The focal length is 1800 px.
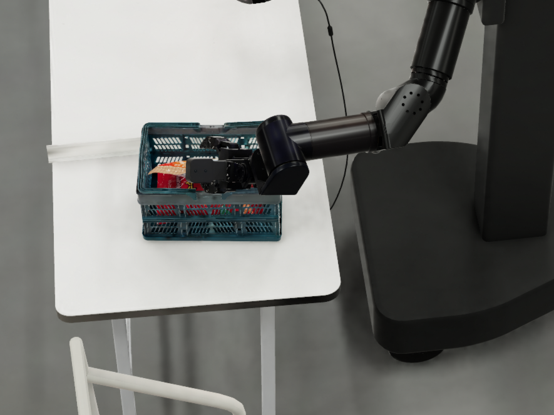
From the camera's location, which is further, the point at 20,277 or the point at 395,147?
the point at 20,277

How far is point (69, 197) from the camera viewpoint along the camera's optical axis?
13.024ft

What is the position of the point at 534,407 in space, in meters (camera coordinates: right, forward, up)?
(0.642, 4.494, -0.498)

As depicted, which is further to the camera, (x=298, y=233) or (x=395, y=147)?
(x=298, y=233)

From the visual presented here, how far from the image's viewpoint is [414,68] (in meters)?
3.532

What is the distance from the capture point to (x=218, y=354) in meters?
4.612

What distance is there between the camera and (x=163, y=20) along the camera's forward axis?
433.1 centimetres

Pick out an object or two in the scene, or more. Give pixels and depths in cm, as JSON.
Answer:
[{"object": "dark blue crate", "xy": [232, 230], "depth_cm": 389.6}, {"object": "snack bag", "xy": [177, 170], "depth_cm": 377.5}, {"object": "white strip", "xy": [114, 148], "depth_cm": 403.9}, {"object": "white wire rack", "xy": [79, 359], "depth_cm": 296.6}]

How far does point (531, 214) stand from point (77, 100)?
1.145 m

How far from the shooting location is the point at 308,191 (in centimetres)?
397.2

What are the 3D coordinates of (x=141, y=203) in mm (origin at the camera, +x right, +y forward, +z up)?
(-285, 3788, 9)

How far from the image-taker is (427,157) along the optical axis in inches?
184.19

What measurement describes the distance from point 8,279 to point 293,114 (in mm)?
1077

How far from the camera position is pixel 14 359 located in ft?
15.125

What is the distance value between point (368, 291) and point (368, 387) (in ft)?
0.810

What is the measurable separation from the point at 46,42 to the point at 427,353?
160.0cm

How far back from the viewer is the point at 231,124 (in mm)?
3889

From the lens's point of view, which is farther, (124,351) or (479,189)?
(479,189)
